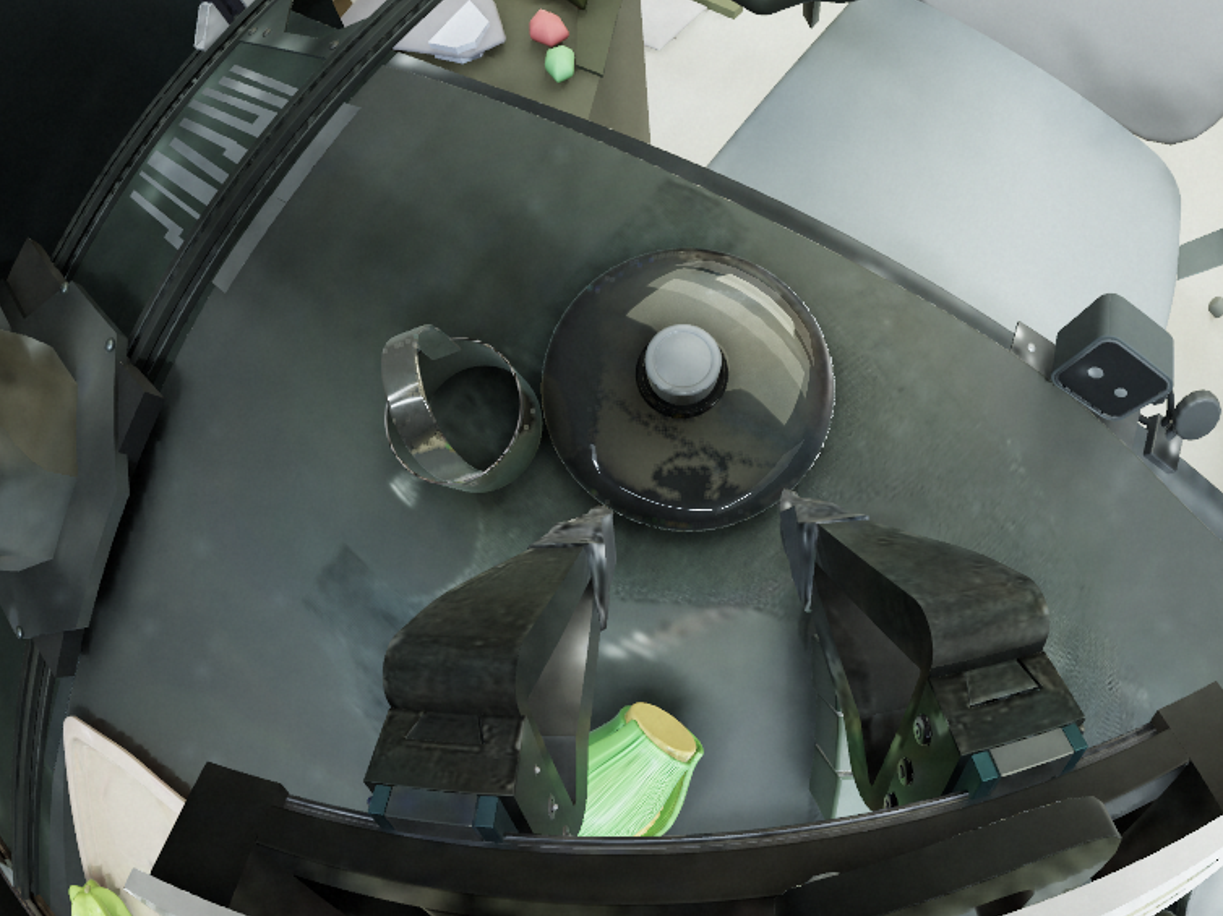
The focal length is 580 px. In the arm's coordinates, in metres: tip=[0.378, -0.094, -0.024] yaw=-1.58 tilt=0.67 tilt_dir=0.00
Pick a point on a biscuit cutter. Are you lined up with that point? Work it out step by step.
Biscuit cutter: at (425, 438)
Going straight down, the gripper lands at: (689, 521)
Offset right in the picture ≈ -0.075 m
Offset up in the picture ≈ 0.025 m
Picture right, in the arm's axes = (cos(yaw), sin(yaw)) = (cos(-1.58), sin(-1.58)) = (-0.009, -1.000)
Picture up, in the arm's axes = (-sin(yaw), cos(yaw)) = (1.000, -0.009)
Move = offset right · picture right + offset up · picture up = -0.075 · (-0.009, -1.000) + 0.025 · (1.000, -0.009) = (0.026, 0.075) m
New position = tip + move = (0.378, -0.094) + (0.026, 0.075) = (0.404, -0.019) m
Length of the move = √(0.026² + 0.075²) = 0.079 m
Lined up (within 0.02 m)? 0.079 ≥ 0.02, so no
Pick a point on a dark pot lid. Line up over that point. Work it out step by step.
Dark pot lid: at (665, 406)
Going straight down, the gripper lands at: (689, 521)
Offset right in the picture ≈ -0.005 m
Offset up in the picture ≈ 0.041 m
Picture right, in the arm's axes = (cos(yaw), sin(yaw)) = (cos(-1.58), sin(-1.58)) = (-0.009, -1.000)
Picture up, in the arm's axes = (-sin(yaw), cos(yaw)) = (1.000, -0.009)
Move = offset right · picture right + offset up · picture up = -0.005 · (-0.009, -1.000) + 0.041 · (1.000, -0.009) = (0.041, 0.005) m
New position = tip + move = (0.378, -0.094) + (0.041, 0.005) = (0.419, -0.089) m
Length of the move = √(0.041² + 0.005²) = 0.041 m
Lined up before the move (within 0.02 m)? 0.041 ≥ 0.02, so no
